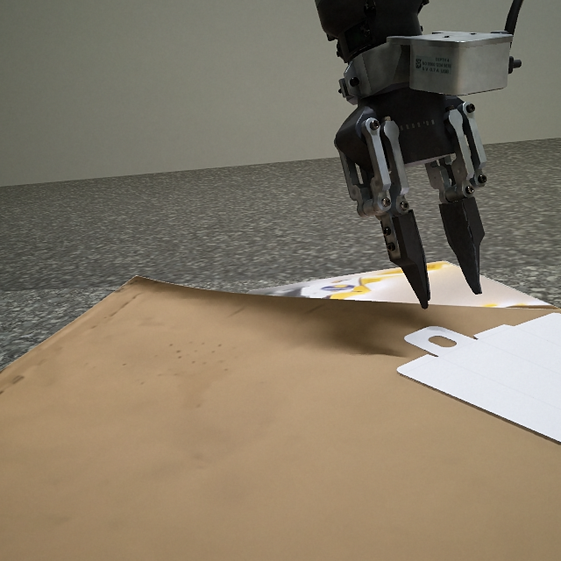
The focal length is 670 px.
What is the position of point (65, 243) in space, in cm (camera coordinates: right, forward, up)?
(-55.7, 174.6, 9.6)

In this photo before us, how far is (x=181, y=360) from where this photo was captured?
0.468 m

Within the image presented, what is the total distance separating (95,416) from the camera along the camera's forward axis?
40.5 centimetres

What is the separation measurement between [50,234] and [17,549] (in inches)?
65.71

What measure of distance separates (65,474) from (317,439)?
0.134 m

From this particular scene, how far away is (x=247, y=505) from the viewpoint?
1.035 feet

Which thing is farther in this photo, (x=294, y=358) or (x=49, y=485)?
(x=294, y=358)

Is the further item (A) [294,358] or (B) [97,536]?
(A) [294,358]

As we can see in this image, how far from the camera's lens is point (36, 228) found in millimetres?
1975

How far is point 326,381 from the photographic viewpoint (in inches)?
16.55

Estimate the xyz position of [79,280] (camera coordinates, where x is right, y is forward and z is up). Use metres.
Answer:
(-0.419, 1.404, 0.001)

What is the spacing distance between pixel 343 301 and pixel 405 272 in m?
0.122

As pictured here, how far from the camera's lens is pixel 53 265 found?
154.8 cm

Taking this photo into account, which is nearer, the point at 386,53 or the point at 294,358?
the point at 386,53

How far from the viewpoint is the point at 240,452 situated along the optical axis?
0.357 metres

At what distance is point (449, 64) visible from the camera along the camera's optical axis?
1.165ft

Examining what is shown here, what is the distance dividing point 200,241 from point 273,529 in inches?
52.37
